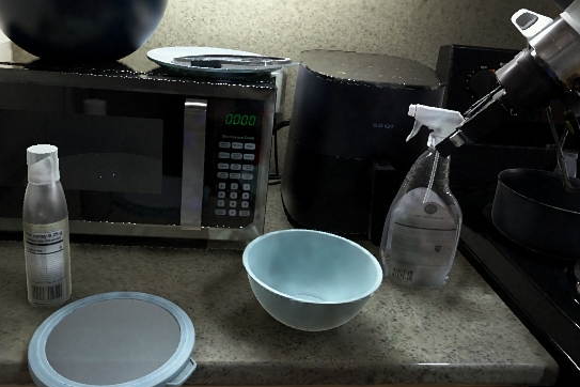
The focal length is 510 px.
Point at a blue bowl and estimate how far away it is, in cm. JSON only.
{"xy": [317, 275], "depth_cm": 75.2}
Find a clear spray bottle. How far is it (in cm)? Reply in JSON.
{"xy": [417, 206], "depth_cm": 75.6}
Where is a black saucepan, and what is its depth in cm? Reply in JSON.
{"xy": [535, 213], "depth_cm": 77.8}
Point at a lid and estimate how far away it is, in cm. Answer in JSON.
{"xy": [147, 347], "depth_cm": 59.3}
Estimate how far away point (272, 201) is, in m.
1.049
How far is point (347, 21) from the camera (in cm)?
108.3
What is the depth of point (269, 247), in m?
0.739
